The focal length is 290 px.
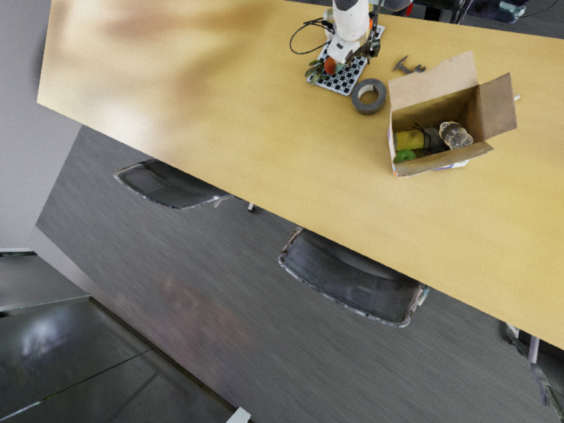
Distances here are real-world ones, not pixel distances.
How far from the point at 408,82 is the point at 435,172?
0.35 metres

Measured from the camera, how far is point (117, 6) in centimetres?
165.5

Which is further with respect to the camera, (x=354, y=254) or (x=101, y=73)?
(x=101, y=73)

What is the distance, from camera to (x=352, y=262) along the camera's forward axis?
1.13 m

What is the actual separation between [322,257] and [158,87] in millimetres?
1213

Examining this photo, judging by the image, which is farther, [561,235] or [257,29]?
[257,29]

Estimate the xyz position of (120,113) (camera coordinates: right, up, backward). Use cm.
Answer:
(-88.8, 53.8, -157.2)

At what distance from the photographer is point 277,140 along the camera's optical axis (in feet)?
4.07

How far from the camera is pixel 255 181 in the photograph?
1.26 metres

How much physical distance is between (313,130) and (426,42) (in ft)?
1.70

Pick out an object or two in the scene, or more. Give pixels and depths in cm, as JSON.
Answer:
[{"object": "tape roll", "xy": [371, 84], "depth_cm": 107.9}, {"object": "plump toy", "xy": [333, 65], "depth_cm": 111.2}, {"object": "cardboard snack box", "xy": [484, 103], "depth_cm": 78.0}]

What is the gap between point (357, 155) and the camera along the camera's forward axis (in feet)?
3.67

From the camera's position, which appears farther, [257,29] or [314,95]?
[257,29]

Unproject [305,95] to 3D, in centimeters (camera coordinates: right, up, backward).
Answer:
(9.8, 49.4, -121.5)

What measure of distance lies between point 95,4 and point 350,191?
1.91 meters

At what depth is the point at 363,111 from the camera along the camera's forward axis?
1.09 meters

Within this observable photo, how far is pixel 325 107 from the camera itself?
1.18 meters

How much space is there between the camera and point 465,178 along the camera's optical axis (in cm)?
98.7
